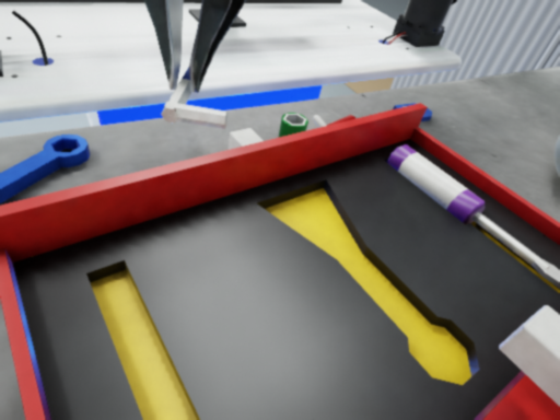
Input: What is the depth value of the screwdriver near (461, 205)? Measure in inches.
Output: Roughly 7.8 inches.
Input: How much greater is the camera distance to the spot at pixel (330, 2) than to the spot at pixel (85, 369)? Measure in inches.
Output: Approximately 23.0 inches.
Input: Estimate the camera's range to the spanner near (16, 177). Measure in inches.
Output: I'd say 9.8 inches.
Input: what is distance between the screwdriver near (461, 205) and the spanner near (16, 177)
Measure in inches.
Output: Somewhere around 10.8 inches.
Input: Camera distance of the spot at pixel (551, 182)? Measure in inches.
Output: It's 14.7 inches away.
